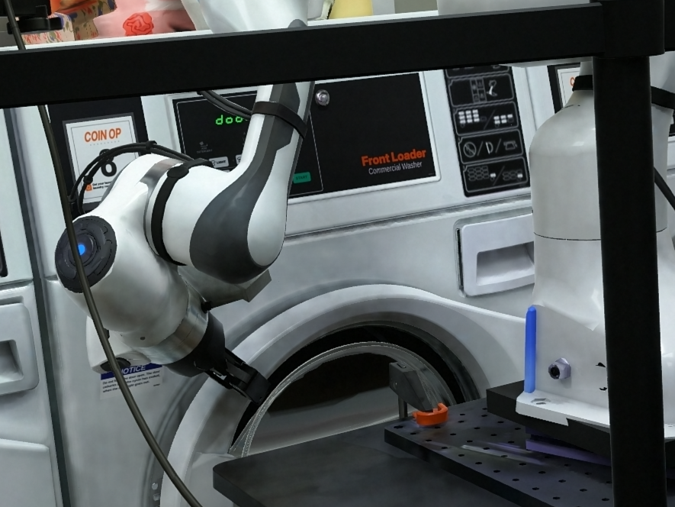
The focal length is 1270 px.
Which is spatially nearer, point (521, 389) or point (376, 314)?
point (521, 389)

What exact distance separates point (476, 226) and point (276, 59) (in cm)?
106.8

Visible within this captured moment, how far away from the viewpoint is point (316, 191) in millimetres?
1524

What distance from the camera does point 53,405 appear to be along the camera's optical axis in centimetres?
144.1

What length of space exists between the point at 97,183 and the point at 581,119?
60.3cm

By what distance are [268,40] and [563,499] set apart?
50.4 centimetres

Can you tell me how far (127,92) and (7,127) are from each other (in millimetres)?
899

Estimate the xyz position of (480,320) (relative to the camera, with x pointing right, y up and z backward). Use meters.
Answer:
(0.180, -0.084, -1.600)

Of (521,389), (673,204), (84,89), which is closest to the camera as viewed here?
(84,89)

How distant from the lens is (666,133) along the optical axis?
1019 mm

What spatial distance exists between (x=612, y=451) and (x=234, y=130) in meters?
0.898

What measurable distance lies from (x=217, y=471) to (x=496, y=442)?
24.4 centimetres

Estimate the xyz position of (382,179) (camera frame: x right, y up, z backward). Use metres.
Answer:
(0.055, 0.092, -1.568)

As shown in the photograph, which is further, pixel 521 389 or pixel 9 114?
pixel 9 114

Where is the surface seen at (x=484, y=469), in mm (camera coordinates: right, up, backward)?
(118, -173, -1024)

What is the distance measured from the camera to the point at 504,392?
42.49 inches

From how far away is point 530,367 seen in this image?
1.051 meters

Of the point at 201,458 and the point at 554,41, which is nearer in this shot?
the point at 554,41

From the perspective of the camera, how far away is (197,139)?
4.784ft

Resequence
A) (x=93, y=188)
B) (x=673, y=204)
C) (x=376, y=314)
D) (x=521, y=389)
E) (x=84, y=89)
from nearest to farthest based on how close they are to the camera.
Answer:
(x=84, y=89) → (x=673, y=204) → (x=521, y=389) → (x=93, y=188) → (x=376, y=314)

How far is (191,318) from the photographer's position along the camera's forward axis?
1.251 m

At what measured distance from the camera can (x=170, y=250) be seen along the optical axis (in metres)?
1.195

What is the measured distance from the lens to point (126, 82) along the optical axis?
0.566 m
